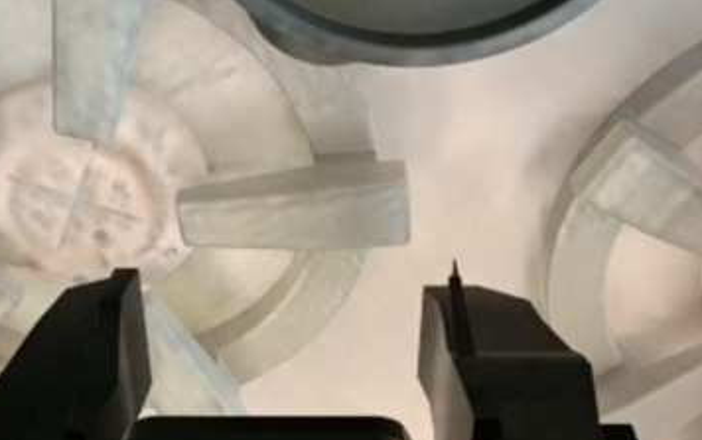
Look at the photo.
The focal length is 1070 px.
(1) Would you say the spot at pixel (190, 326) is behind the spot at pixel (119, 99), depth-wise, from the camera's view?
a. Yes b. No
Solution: a
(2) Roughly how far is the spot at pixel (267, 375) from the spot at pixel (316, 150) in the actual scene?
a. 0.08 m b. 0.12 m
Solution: a
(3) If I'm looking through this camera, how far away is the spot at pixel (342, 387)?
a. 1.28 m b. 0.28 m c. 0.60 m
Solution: b
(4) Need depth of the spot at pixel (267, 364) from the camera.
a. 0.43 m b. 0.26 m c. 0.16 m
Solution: b
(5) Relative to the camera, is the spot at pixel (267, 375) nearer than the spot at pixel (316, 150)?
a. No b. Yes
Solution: a
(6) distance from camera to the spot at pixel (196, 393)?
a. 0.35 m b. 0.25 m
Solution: b
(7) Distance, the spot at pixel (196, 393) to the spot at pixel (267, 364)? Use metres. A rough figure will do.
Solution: 0.02 m
